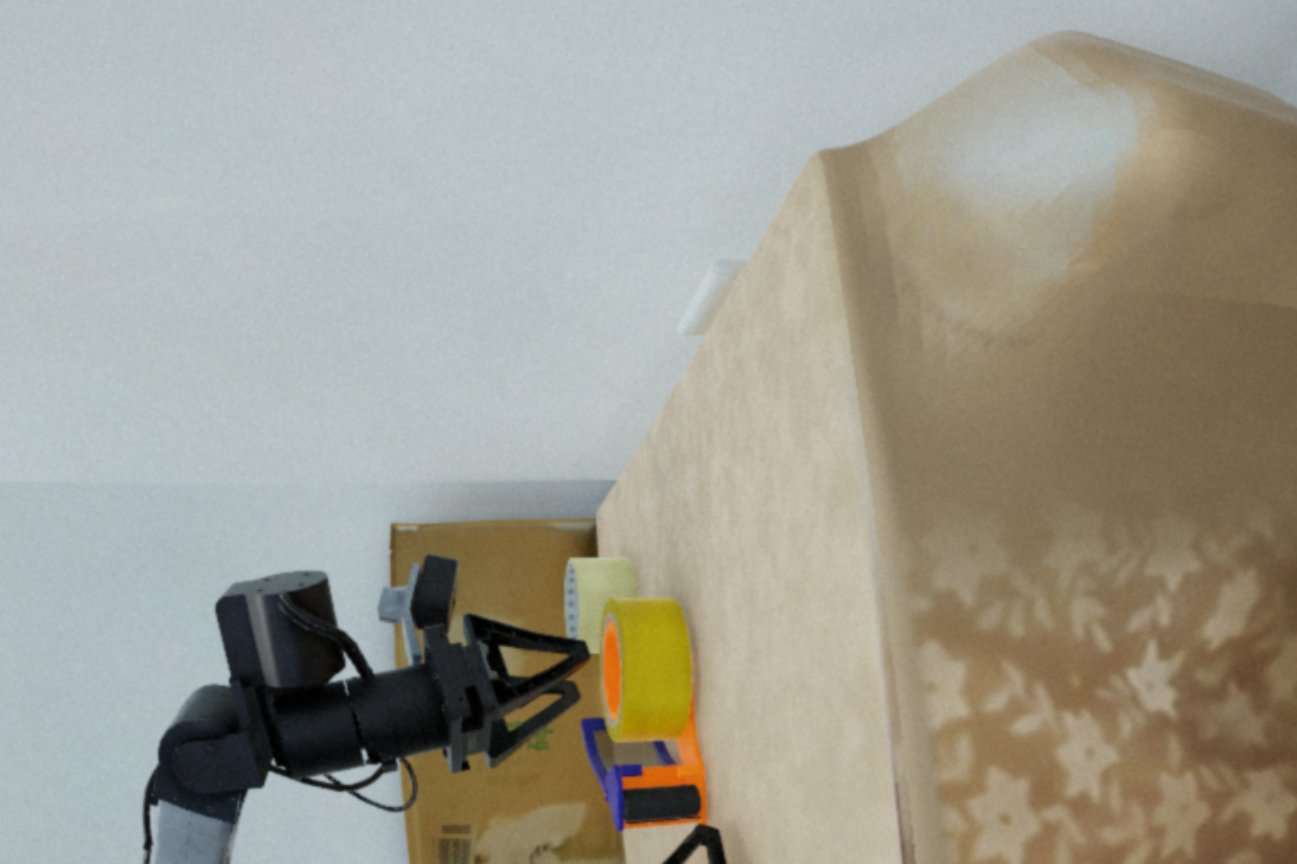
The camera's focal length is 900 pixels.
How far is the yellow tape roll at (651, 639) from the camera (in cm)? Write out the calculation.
Real span ≈ 9.9 cm
Edges: (645, 598), (645, 740)
Span in the image = 740 − 598 = 142 px
Depth = focal length × real span ÷ span in the image = 900 × 9.9 ÷ 142 = 62.7 cm
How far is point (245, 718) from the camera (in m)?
0.452
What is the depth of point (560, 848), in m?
0.803
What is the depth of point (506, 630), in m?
0.543
